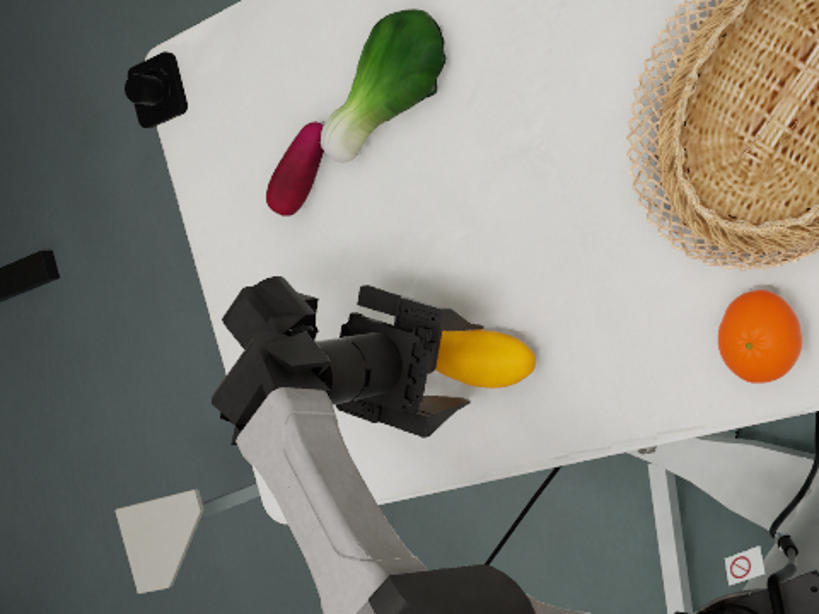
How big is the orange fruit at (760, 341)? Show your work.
Physical span: about 8.2 cm
Endpoints: (760, 289), (760, 383)
Span in pixels = 383 - 289 = 94 px
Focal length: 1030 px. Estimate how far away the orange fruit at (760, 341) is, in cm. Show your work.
Distance = focal length * physical span / span in pixels = 1030 * 8.2 / 94 = 89.9 cm
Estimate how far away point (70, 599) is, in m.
2.524
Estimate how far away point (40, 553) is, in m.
2.559
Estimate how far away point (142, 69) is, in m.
1.238
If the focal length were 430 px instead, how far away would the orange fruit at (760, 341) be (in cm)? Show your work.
Distance = focal length * physical span / span in pixels = 430 * 8.2 / 94 = 37.5 cm
